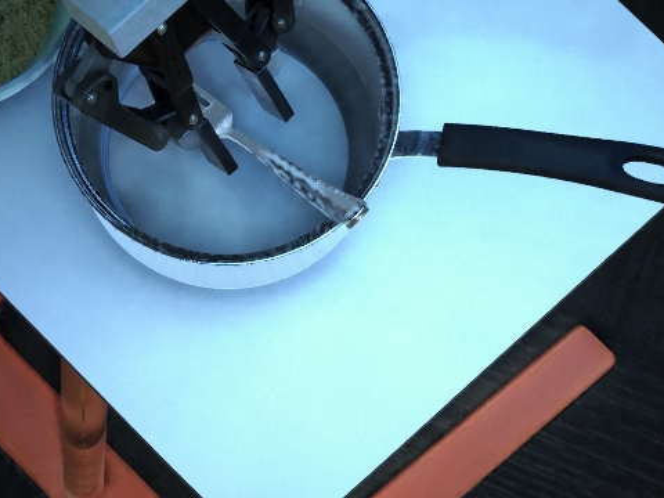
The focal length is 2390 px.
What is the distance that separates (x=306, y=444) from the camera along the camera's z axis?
1.253 meters

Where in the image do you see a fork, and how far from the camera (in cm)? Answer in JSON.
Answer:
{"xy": [320, 197], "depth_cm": 119.7}

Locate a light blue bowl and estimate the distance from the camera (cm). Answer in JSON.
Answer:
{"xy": [50, 49], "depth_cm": 122.6}

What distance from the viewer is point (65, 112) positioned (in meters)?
1.199

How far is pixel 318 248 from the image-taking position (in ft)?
4.038

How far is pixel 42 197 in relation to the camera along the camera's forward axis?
1.283 meters

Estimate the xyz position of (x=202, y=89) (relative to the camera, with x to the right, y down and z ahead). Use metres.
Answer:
(-0.070, -0.086, 1.285)

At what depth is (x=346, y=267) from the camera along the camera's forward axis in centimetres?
127.9

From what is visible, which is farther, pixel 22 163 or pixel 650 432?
pixel 650 432

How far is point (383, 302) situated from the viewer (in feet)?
4.181

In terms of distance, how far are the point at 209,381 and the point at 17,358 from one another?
65.4cm

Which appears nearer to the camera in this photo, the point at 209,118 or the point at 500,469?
the point at 209,118

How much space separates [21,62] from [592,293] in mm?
757

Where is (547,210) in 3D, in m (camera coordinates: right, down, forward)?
(0.116, -0.021, 1.291)

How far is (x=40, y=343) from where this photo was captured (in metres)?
1.902

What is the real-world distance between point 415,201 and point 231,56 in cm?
12.8

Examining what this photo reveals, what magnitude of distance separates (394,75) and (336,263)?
0.412ft

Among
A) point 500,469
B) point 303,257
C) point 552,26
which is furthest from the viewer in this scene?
point 500,469

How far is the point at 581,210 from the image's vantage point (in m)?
1.291
